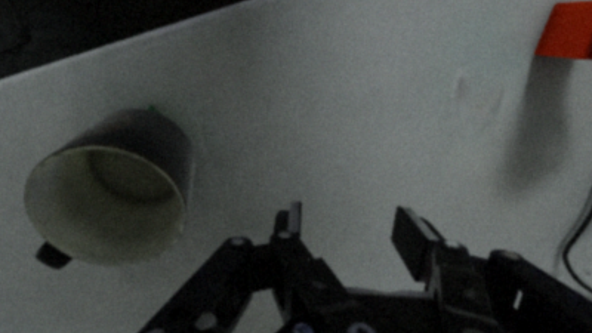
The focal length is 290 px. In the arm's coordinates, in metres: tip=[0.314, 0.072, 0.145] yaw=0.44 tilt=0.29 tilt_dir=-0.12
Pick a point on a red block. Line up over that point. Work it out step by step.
Red block: pixel (573, 22)
Where the gripper would land: (289, 125)
Gap right in the image ≈ 0.275 m
Gap up in the image ≈ 0.100 m
Image right, in the arm's axes = (cos(yaw), sin(yaw)) = (cos(0.44), sin(0.44)) = (0.905, 0.426)
Image up, in the arm's axes = (-sin(yaw), cos(yaw)) = (-0.426, 0.905)
Move = gap right · image right + gap up · image up = 0.275 · (0.905, 0.426) + 0.100 · (-0.426, 0.905) = (0.206, 0.208) m
New position = tip + move = (0.314, 0.072) + (0.206, 0.208) = (0.520, 0.280) m
Length of the move = √(0.206² + 0.208²) = 0.293 m
Lined up before moving (within 0.02 m)? 0.293 ≥ 0.02, so no
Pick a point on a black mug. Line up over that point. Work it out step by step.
Black mug: pixel (122, 193)
Where the gripper would land: (289, 125)
Gap right in the image ≈ -0.161 m
Gap up in the image ≈ -0.039 m
Image right, in the arm's axes = (cos(yaw), sin(yaw)) = (cos(0.44), sin(0.44)) = (0.905, 0.426)
Image up, in the arm's axes = (-sin(yaw), cos(yaw)) = (-0.426, 0.905)
Move = gap right · image right + gap up · image up = -0.161 · (0.905, 0.426) + (-0.039) · (-0.426, 0.905) = (-0.129, -0.104) m
New position = tip + move = (0.314, 0.072) + (-0.129, -0.104) = (0.185, -0.032) m
Length of the move = √((-0.129)² + (-0.104)²) = 0.166 m
Lined up before moving (within 0.02 m)? 0.166 ≥ 0.02, so no
